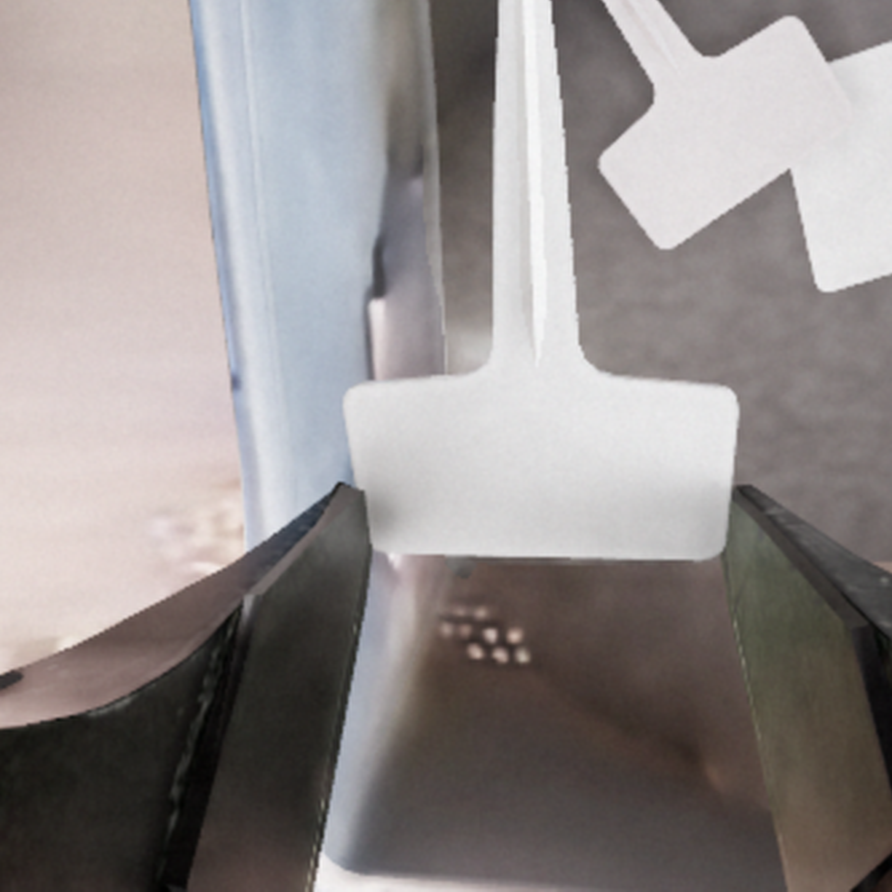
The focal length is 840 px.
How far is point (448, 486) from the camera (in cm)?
14.1
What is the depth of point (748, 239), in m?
0.242
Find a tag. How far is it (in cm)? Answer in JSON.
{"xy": [494, 435], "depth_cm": 13.6}
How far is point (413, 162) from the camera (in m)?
0.226
